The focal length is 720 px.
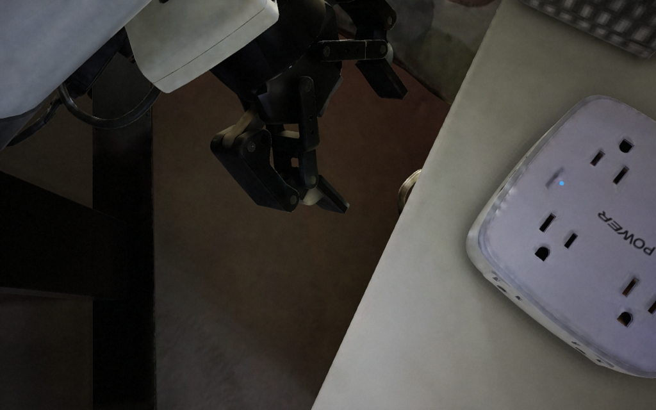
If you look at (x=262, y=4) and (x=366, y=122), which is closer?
(x=262, y=4)

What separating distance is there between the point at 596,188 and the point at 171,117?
2.850ft

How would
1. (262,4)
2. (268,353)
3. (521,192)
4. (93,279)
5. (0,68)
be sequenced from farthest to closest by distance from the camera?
(268,353)
(93,279)
(521,192)
(262,4)
(0,68)

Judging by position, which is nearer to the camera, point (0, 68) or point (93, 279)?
point (0, 68)

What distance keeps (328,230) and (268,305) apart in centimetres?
14.1

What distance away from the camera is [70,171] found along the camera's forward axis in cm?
110.3

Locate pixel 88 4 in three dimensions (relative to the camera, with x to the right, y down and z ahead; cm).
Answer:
(-7.5, -6.3, 22.7)

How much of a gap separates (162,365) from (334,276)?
27.9 cm

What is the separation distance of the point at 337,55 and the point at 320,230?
0.642 metres

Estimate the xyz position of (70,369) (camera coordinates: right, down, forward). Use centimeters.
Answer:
(-37.5, 24.0, 105.1)

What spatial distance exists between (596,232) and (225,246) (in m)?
0.792

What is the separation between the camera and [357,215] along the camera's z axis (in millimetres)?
1057

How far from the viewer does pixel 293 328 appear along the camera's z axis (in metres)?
1.036

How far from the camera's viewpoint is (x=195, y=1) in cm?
30.4

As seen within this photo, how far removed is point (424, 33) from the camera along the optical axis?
0.812 m

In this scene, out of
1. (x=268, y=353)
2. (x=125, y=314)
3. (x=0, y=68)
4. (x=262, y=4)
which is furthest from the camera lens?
(x=268, y=353)

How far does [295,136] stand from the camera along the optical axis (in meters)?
0.430

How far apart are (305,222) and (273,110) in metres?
0.659

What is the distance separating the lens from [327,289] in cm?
104.2

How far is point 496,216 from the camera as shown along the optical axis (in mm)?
326

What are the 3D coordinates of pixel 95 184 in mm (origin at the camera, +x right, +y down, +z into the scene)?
(-305, -26, 946)

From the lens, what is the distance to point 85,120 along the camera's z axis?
0.364 m

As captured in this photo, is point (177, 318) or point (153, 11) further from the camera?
point (177, 318)
